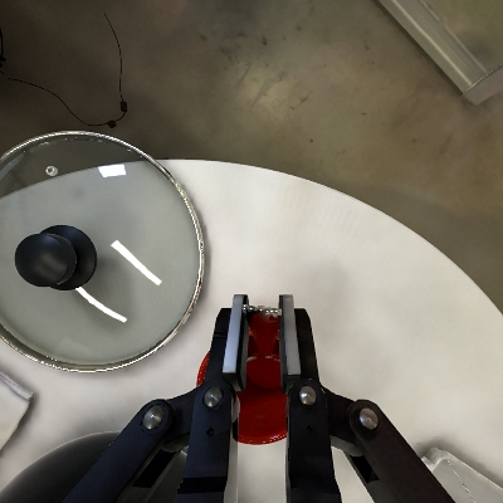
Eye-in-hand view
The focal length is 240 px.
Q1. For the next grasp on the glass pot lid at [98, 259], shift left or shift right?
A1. left

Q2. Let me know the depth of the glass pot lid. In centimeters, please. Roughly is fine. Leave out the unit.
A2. 22

